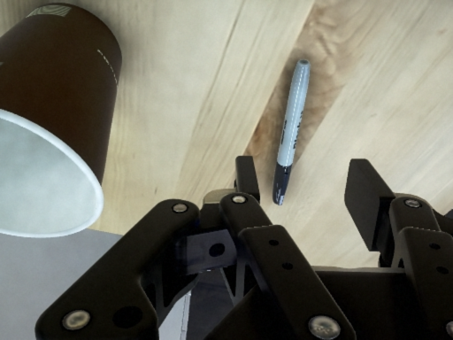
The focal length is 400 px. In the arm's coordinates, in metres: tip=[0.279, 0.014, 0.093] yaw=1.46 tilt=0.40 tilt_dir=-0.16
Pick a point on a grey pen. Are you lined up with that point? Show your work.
Grey pen: pixel (301, 73)
Where the gripper would land: (284, 49)
Error right in the image ≈ 0.011 m
Error up in the image ≈ -0.010 m
Image right, in the arm's axes = (cos(yaw), sin(yaw)) = (cos(1.46), sin(1.46)) = (0.111, 0.994)
Image up, in the arm's axes = (-sin(yaw), cos(yaw)) = (-0.994, 0.111)
Move = error right · image right + error up · image up = 0.011 · (0.111, 0.994) + (-0.010) · (-0.994, 0.111) = (0.011, 0.010) m
Goal = tip + move = (0.279, 0.014) + (0.011, 0.010) = (0.290, 0.024) m
Length of the move = √(0.011² + 0.010²) = 0.015 m
Lined up (within 0.02 m)? 0.015 < 0.02, so yes
